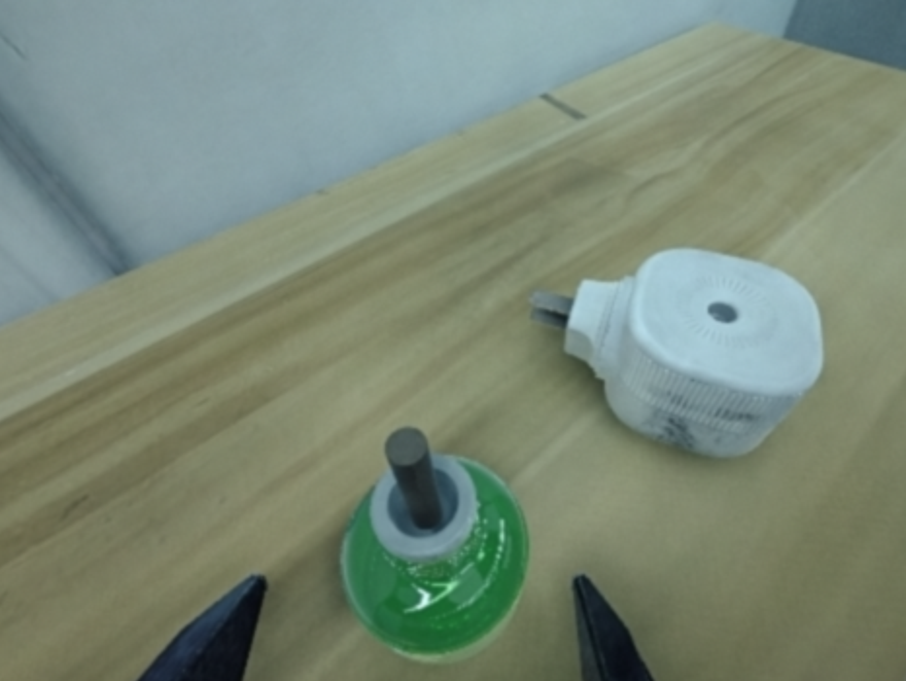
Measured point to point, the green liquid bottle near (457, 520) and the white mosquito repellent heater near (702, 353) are 8cm apart.
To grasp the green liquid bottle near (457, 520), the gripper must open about 4cm.
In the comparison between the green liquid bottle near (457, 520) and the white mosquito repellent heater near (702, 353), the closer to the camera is the green liquid bottle.
